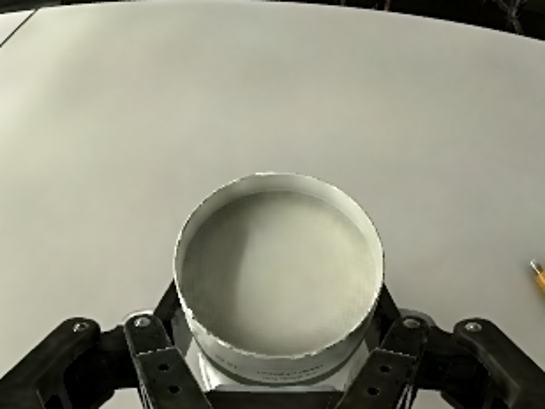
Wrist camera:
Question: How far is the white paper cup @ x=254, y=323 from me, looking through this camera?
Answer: About 112mm.

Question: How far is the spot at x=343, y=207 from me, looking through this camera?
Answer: About 132mm.

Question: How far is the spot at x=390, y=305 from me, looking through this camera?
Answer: About 128mm.

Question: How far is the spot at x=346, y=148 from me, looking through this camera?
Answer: About 286mm.

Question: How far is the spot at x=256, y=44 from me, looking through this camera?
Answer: About 366mm.

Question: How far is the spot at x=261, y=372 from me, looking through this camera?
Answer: About 107mm.

